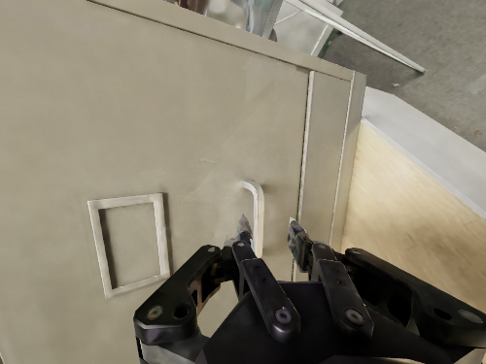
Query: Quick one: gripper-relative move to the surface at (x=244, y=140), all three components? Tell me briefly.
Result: I'd say 0.8 inches to the left, 3.2 inches up and 2.1 inches forward.
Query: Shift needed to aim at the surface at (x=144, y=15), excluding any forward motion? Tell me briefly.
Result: Correction is 3.8 inches to the left and 6.6 inches up.
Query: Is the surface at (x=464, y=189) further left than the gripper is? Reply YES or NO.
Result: NO
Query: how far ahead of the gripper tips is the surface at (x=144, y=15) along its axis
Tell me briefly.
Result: Looks like 0.3 inches.
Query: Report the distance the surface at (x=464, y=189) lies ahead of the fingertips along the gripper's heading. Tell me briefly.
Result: About 6.3 inches along the axis.
